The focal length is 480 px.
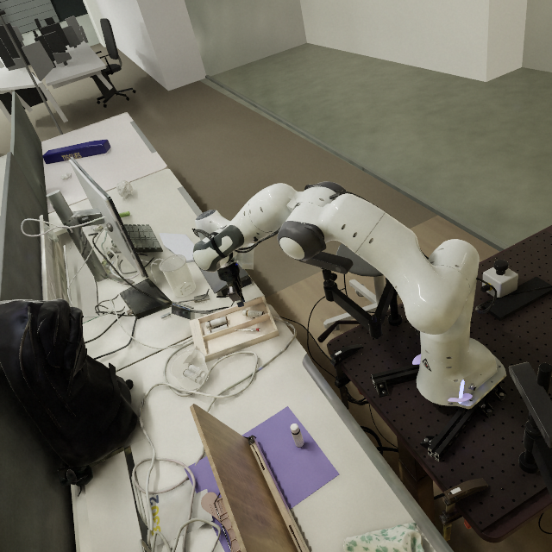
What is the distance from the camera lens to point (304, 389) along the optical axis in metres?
1.43

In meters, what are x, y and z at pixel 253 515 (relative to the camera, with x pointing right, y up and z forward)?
(-0.047, -0.488, 0.986)

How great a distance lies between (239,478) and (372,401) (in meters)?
0.44

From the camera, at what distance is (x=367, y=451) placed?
1.23 m

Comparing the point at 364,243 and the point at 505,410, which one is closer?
the point at 364,243

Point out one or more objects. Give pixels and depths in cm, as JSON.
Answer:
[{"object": "monitor", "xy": [101, 197], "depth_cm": 177.1}, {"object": "wooden board", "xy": [269, 524], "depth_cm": 102.2}, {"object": "black backpack", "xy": [40, 366], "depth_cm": 118.5}]

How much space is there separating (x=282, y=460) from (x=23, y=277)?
1197 mm

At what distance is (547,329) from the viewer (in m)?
1.37

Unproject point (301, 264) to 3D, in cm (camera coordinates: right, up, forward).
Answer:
(16.6, 7.6, 315.6)

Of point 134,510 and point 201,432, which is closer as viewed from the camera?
point 201,432

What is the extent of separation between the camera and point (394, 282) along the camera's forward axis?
40.54 inches

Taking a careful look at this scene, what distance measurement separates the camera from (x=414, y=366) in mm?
1331

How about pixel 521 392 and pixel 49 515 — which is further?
pixel 49 515

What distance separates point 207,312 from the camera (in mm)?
1778

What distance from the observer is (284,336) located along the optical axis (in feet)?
5.33

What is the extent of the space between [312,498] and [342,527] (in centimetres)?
10.0

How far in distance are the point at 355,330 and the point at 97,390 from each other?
0.79 metres

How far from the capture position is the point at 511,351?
52.59 inches
